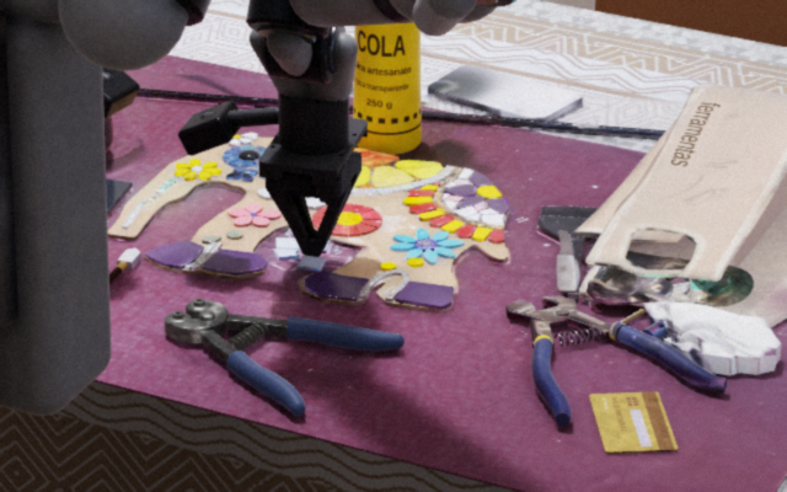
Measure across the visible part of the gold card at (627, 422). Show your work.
True size ≈ 5.5 cm
Endpoints: (596, 423), (668, 421)
Size in pixels = √((668 - 596)² + (423 - 421)²) = 72 px
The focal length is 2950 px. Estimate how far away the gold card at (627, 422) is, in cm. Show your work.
Depth = focal length · true size / size in pixels = 2950 · 5.5 / 72 = 225.3 cm
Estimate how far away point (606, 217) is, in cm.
246.5
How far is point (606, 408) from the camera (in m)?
2.23
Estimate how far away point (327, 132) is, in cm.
235.2
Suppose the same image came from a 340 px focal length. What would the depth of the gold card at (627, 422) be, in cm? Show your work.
Depth = focal length · true size / size in pixels = 340 · 5.5 / 72 = 26.0 cm
